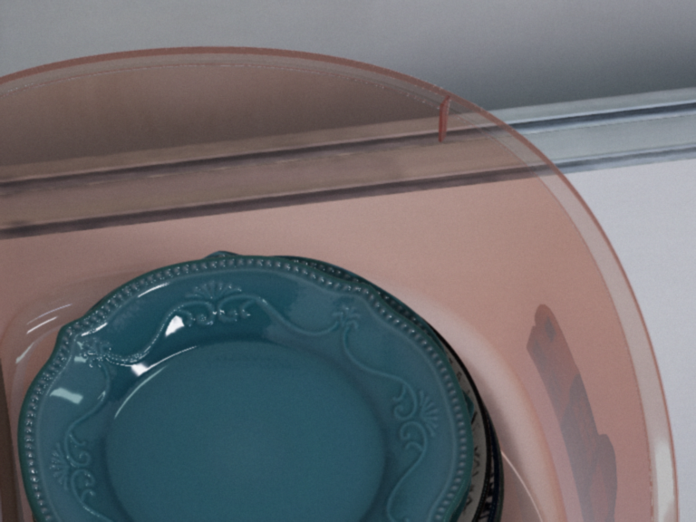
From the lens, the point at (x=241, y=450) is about 1.29 m away.
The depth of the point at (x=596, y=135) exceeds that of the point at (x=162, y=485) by 0.22 m.
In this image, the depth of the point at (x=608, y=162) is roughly 1.50 m.
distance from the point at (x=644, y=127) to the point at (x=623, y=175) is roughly 0.05 m
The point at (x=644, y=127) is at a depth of 1.51 m.
